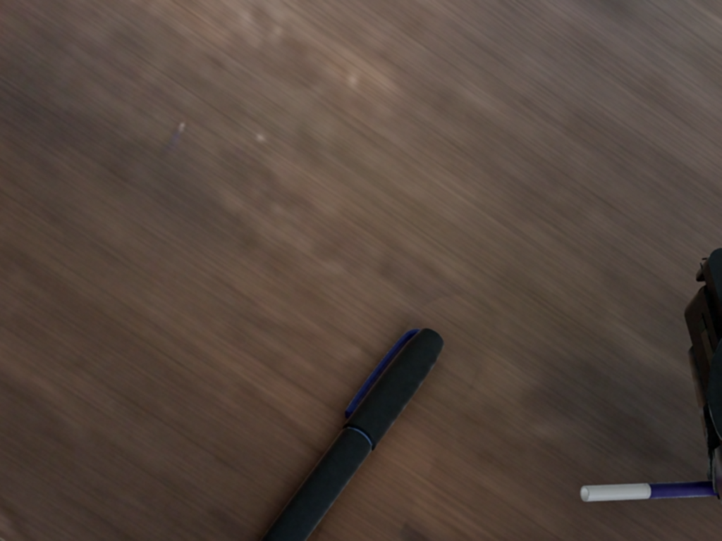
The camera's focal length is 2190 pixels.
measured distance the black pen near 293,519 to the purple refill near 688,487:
143 mm
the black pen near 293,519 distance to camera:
738 mm
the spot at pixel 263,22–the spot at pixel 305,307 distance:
117 mm
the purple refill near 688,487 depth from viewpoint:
774 mm
